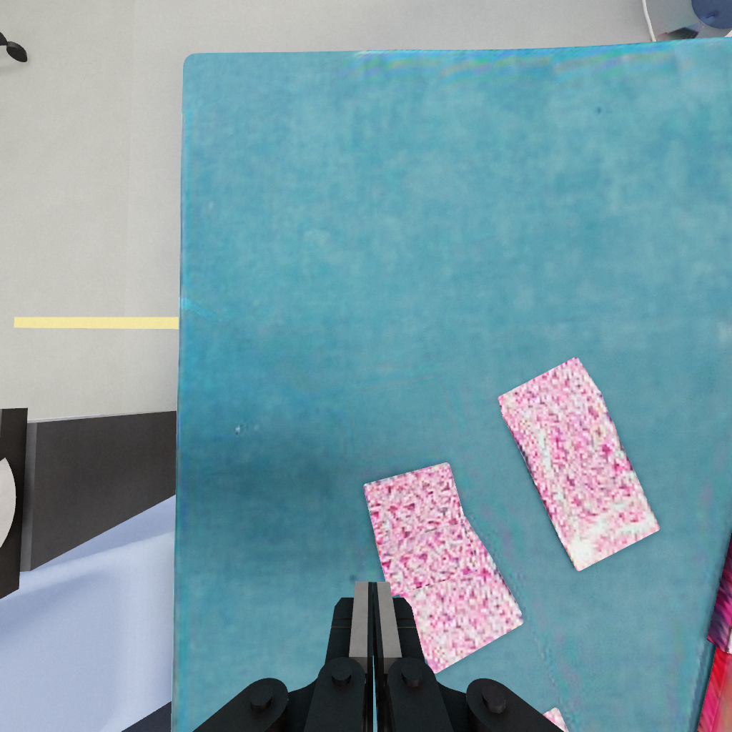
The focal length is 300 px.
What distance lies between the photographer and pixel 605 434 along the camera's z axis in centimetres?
29.4

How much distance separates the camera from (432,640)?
0.28 m

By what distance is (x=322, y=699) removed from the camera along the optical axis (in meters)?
0.07

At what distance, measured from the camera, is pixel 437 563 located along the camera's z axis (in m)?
0.28

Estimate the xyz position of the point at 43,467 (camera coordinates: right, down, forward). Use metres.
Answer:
(-0.325, 0.103, 0.304)

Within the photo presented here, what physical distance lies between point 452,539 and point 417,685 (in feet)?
0.79

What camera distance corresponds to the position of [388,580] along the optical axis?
28.2 cm

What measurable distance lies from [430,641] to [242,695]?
28.5 centimetres

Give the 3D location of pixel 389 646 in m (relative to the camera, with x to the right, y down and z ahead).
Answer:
(0.007, 0.080, 0.086)

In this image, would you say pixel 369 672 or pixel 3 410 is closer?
pixel 369 672

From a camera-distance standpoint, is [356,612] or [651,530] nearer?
[356,612]

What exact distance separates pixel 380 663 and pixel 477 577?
0.25m

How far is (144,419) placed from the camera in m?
0.45

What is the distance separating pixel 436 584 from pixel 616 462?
0.684 ft

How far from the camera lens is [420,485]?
0.29m

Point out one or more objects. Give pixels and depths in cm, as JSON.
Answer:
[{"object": "pink speckled card", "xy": [405, 499], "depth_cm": 28.9}, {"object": "pink strip", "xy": [450, 604], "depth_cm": 28.1}, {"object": "pink speckled rectangle", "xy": [545, 417], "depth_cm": 29.7}]

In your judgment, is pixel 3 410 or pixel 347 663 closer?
pixel 347 663

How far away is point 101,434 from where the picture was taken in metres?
0.37
